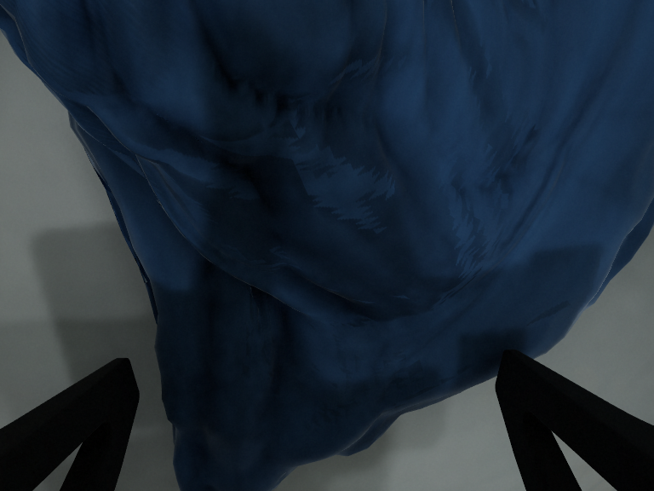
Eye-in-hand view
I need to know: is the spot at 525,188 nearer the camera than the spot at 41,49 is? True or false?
False.
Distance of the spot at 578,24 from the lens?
3.1in.
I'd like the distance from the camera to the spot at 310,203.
2.9in.
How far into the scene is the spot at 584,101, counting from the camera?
3.5in.
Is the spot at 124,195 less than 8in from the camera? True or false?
True.
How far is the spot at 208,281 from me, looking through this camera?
3.4in.
